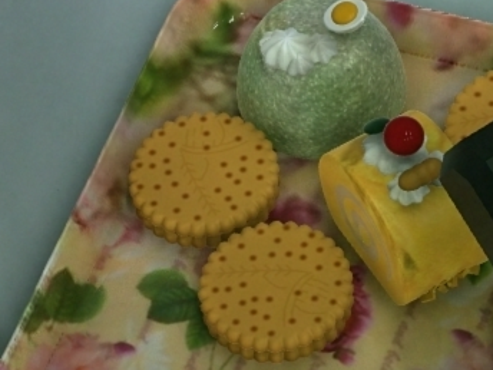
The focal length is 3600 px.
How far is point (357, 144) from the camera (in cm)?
113.5
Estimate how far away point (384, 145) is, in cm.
112.4
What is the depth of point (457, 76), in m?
1.201
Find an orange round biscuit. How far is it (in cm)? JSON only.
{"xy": [283, 306], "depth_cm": 113.1}
